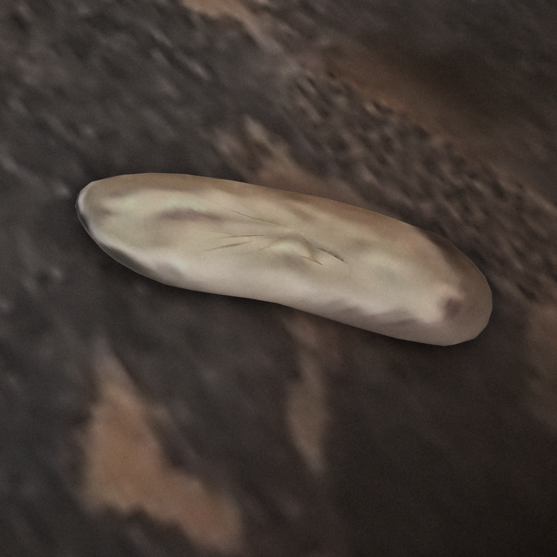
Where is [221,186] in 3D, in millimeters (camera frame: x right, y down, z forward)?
(-15, -25, 330)

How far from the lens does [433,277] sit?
1.096ft

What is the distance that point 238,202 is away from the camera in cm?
32.4

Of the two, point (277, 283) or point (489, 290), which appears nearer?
point (277, 283)

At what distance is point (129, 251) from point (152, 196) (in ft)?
0.053

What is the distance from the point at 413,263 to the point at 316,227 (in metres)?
0.029

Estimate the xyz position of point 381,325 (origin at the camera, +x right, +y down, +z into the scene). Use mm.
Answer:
(28, 13, 330)

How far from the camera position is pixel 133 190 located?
12.58 inches

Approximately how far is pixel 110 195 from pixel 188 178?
23 millimetres

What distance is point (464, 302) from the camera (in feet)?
1.106

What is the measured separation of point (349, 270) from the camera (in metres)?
0.325

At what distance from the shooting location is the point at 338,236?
328 millimetres

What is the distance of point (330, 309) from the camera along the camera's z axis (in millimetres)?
328

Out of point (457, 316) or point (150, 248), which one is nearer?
point (150, 248)

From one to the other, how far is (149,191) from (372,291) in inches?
2.54

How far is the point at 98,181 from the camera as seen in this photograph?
324 millimetres

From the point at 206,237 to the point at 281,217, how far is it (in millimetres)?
23

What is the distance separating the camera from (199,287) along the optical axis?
32.1 cm

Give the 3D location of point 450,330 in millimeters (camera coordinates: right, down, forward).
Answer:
(47, 14, 332)

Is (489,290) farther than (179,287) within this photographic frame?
Yes

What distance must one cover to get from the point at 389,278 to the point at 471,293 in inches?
1.05
